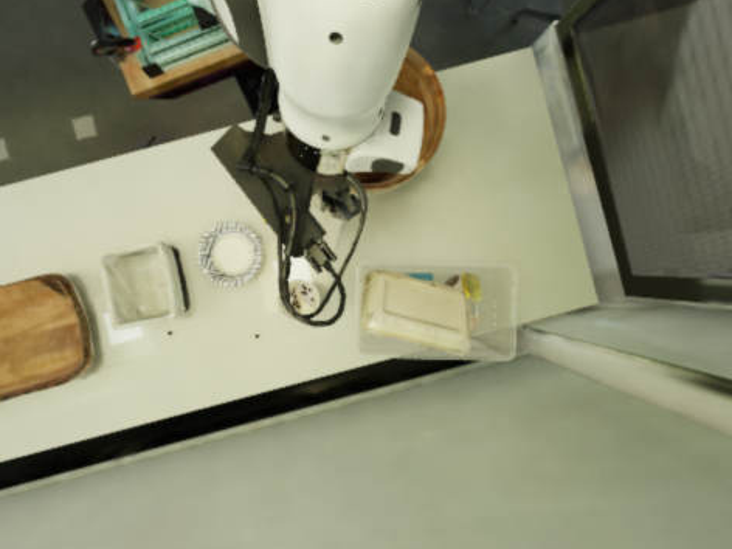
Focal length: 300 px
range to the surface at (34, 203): 61.8 cm
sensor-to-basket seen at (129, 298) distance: 63.1 cm
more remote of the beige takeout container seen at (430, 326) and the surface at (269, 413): the surface at (269, 413)
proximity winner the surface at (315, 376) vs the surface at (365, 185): the surface at (365, 185)
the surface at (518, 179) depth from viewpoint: 80.4 cm
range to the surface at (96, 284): 64.3 cm
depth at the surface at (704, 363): 48.5 cm
